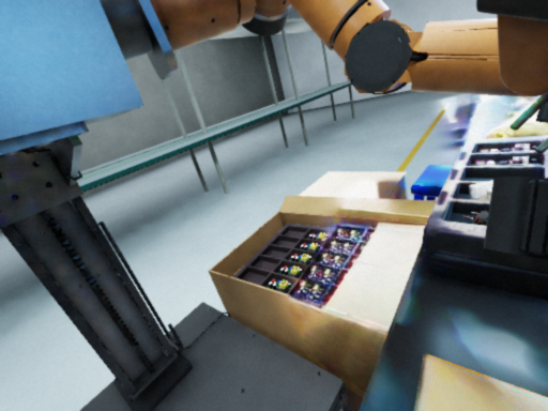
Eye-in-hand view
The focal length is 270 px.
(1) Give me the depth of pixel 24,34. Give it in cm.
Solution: 32 centimetres
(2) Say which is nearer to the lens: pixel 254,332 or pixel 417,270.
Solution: pixel 417,270
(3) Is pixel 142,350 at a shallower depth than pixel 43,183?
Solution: no
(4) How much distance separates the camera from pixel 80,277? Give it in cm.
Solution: 62 centimetres
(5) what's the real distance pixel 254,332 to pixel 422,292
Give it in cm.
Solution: 63 centimetres
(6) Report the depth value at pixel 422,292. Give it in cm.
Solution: 35 centimetres
